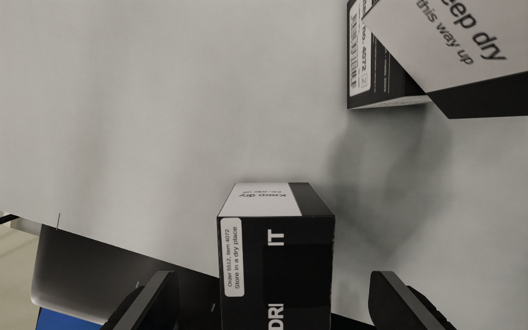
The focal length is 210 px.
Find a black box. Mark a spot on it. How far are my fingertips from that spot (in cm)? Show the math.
Where the fingertips would meet: at (273, 283), depth ≈ 9.2 cm
Black box: at (292, 224), depth ≈ 8.4 cm
Ahead = object depth − fingertip depth = 8.4 − 9.2 = -0.8 cm
Right of the fingertips ≈ 0.7 cm
Down from the fingertips ≈ -2.8 cm
Total distance = √(ahead² + right² + down²) = √((-0.8)² + 0.7² + (-2.8)²) = 3.0 cm
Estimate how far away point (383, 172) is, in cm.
13.5
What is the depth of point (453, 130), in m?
0.13
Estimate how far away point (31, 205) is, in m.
0.14
